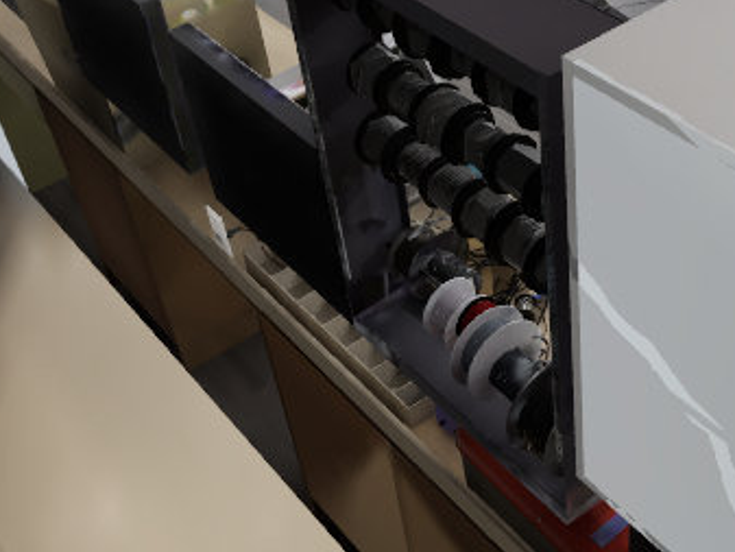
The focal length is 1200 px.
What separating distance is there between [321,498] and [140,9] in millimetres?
1514

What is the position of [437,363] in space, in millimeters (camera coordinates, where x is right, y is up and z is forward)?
(140, -176, 2415)

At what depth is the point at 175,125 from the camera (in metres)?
2.911

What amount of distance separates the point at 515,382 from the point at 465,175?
1.241ft

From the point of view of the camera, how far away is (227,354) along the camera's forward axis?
168.38 inches

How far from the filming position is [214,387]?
4167 mm

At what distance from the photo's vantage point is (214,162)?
279.0cm

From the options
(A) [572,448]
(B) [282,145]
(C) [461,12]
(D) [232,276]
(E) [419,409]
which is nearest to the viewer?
(C) [461,12]

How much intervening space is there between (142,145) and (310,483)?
109.5cm

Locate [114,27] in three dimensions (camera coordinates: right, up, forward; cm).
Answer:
(-60.5, 59.5, 294.1)

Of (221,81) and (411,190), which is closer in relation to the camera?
(221,81)

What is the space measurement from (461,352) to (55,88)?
2.113 meters

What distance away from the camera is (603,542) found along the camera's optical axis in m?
2.127

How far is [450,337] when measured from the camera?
2258mm

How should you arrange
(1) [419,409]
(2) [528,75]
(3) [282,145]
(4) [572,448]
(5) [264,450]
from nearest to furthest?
(2) [528,75] < (4) [572,448] < (3) [282,145] < (1) [419,409] < (5) [264,450]

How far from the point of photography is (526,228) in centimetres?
192.3

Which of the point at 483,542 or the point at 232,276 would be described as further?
the point at 232,276

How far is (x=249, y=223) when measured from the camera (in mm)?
2793

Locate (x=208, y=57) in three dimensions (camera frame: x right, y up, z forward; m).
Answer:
(-0.327, 0.450, 2.518)

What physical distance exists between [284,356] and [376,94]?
1178 mm

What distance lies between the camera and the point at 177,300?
13.284ft

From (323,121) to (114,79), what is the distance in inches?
45.53

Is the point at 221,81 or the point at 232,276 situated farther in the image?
the point at 232,276
